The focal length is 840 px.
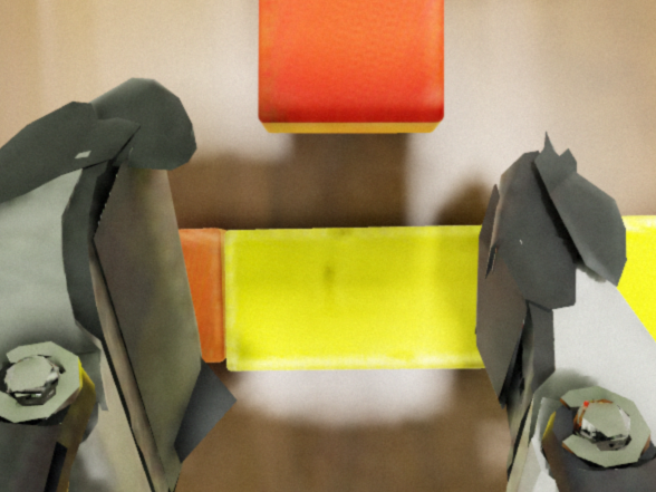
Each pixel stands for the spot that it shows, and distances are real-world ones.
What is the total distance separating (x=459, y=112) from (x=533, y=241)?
0.272 feet

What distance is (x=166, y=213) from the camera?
110 millimetres

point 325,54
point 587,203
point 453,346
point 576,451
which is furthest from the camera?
point 453,346

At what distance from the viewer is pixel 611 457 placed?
7.9cm

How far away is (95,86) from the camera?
18.8cm

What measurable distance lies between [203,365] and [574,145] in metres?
0.101

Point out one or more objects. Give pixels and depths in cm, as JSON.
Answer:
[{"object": "long yellow block", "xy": [432, 276], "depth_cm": 17.2}]

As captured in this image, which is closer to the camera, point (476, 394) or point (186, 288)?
point (186, 288)

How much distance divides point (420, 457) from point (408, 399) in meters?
0.013

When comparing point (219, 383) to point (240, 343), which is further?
point (240, 343)

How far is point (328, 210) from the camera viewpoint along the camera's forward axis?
0.614 feet

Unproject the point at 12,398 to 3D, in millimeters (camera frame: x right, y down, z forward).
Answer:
(-29, 14, 75)

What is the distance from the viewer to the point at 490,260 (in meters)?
0.113

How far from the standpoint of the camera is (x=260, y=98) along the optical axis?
0.128m

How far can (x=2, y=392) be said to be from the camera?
7.7 cm

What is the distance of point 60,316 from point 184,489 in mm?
114

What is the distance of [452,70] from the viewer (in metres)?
0.187

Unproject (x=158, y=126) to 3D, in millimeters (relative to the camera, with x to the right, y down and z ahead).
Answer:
(-19, -14, 94)
